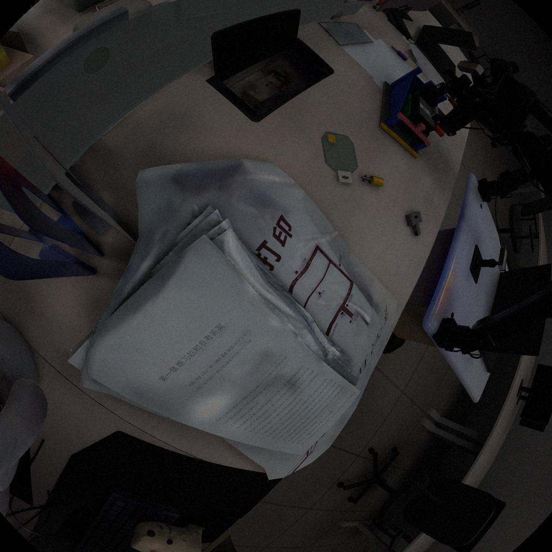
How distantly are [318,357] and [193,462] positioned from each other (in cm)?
27.1

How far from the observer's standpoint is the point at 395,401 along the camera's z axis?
63.08 inches

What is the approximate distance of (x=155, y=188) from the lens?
0.689ft

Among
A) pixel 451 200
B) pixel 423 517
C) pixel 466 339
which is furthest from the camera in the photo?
pixel 451 200

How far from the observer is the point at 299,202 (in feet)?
1.12

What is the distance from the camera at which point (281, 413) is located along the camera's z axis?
27.6cm

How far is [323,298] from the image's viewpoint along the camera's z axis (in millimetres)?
356

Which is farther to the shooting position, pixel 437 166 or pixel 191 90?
pixel 437 166

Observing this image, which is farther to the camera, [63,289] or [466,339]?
[466,339]

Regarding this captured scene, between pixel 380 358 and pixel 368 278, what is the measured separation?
130.5cm

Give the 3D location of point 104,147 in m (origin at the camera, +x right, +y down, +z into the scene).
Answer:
(-0.232, -0.174, 0.252)

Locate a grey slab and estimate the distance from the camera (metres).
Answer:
(347, 31), 0.417 metres

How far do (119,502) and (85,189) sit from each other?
482 millimetres

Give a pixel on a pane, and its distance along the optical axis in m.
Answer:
(344, 162), 0.399 m

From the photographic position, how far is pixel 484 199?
0.69 m

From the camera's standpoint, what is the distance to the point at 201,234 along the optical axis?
24.8 centimetres

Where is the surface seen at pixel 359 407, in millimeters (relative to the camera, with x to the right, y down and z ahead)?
(552, 870, 1440)

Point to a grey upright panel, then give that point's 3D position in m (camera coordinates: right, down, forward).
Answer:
[89, 214], at (-0.237, -0.079, 0.250)

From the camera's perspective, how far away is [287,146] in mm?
361

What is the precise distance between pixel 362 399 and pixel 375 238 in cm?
139.8

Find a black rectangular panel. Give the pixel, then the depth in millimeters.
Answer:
[277, 28], 298 millimeters
